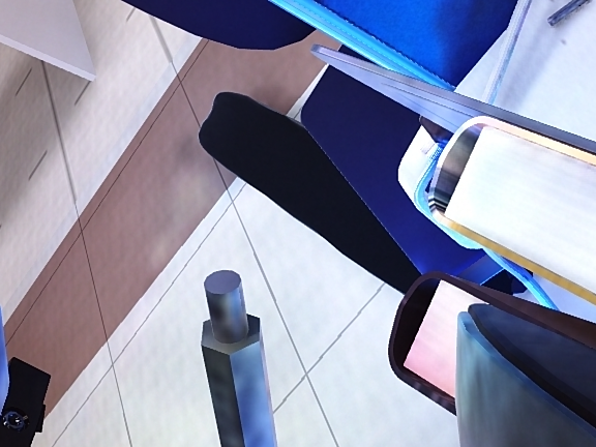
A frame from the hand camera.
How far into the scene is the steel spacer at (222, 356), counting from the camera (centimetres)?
6.8
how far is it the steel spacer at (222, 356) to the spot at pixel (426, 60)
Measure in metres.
0.446
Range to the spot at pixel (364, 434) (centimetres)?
150.3
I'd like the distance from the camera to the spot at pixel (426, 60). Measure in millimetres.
492
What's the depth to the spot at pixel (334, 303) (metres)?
1.659
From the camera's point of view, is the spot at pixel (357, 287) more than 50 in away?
Yes.
